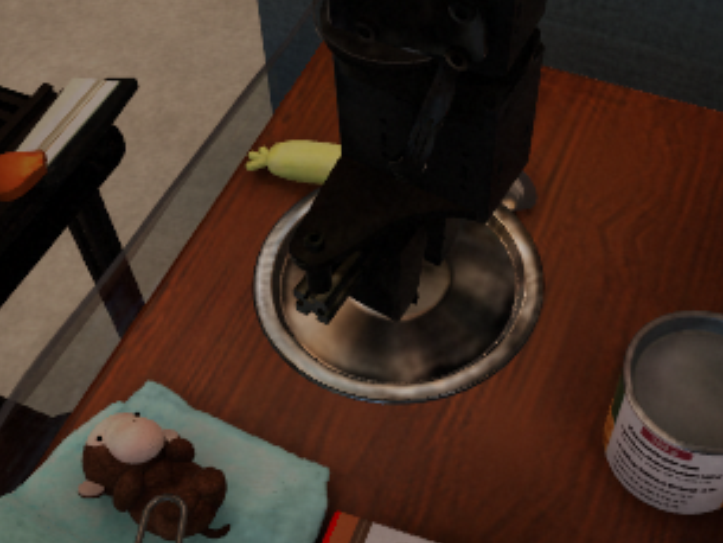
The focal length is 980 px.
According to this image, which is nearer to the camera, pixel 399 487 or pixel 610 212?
pixel 399 487

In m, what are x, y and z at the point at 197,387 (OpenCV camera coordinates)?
(-0.074, 0.053, 0.446)

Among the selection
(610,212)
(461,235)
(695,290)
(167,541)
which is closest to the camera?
(461,235)

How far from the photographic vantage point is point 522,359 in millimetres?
446

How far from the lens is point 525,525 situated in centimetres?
39.6

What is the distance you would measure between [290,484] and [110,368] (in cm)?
11.0

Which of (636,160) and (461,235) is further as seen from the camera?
(636,160)

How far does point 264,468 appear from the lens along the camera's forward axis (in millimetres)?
407

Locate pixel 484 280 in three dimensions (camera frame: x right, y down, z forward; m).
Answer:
(0.043, 0.003, 0.338)

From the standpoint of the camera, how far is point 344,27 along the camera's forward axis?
0.238m

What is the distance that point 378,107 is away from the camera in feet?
0.841

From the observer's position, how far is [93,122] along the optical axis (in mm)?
558

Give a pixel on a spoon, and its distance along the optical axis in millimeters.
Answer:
(297, 162), 506 millimeters

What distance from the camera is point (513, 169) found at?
269 mm

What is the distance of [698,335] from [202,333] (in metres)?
0.225

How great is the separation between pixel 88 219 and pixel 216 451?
280mm

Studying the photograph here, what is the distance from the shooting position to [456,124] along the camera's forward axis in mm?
244

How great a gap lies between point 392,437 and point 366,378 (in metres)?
0.114
